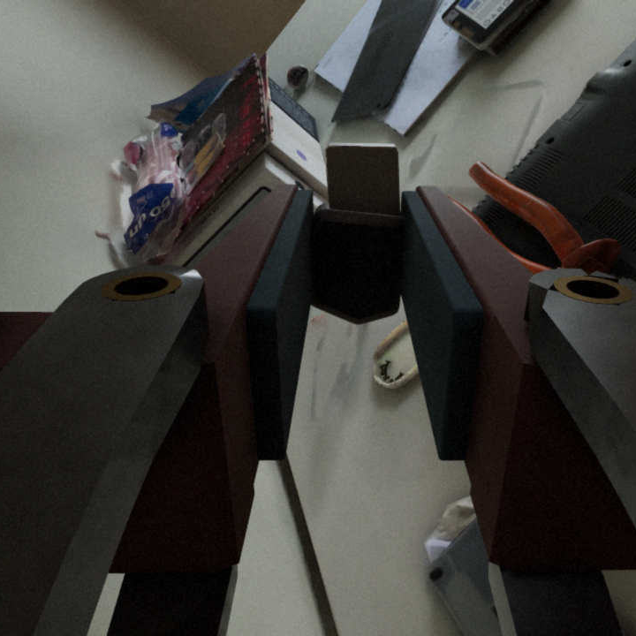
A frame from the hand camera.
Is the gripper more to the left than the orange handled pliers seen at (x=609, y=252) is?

Yes

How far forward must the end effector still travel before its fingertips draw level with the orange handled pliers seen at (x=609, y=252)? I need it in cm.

15.1 centimeters

